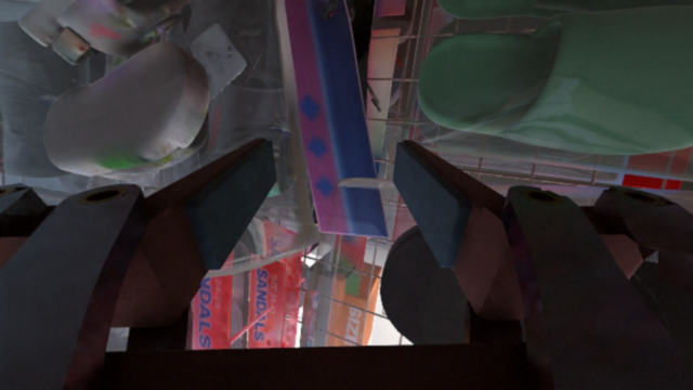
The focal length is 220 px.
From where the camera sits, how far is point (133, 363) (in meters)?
0.019

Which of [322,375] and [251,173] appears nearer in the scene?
[322,375]

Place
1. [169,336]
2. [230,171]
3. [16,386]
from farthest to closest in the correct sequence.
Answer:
[230,171] → [169,336] → [16,386]

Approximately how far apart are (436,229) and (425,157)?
2.8 centimetres

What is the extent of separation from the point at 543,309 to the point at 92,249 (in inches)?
1.82

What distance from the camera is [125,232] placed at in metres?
0.030

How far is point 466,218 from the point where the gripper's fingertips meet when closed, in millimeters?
71

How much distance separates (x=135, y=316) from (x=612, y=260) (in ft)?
0.244

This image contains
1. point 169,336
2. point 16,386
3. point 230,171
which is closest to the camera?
point 16,386

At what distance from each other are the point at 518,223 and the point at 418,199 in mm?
43

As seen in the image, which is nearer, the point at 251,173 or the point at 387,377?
the point at 387,377

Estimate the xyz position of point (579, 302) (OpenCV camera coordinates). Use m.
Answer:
(0.021, 0.010, 0.020)

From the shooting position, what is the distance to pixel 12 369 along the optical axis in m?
0.015

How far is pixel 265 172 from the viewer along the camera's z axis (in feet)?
0.300

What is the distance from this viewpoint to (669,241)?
3.1cm

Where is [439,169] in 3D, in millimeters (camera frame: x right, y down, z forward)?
(28, -8, 67)

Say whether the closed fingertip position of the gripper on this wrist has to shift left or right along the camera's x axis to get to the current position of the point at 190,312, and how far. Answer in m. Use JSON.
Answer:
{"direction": "left", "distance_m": 0.029}

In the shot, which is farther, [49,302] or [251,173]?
[251,173]

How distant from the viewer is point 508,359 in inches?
0.80

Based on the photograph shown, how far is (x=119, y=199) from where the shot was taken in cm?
3.6

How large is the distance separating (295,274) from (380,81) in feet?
0.927

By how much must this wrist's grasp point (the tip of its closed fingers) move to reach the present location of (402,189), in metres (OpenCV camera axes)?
(0.029, 0.015, -0.016)

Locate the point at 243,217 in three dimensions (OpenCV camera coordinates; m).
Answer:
(-0.032, 0.007, 0.070)

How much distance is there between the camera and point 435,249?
6.2 cm

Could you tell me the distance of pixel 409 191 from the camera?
0.276 feet

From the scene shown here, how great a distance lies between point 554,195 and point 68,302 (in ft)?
0.218
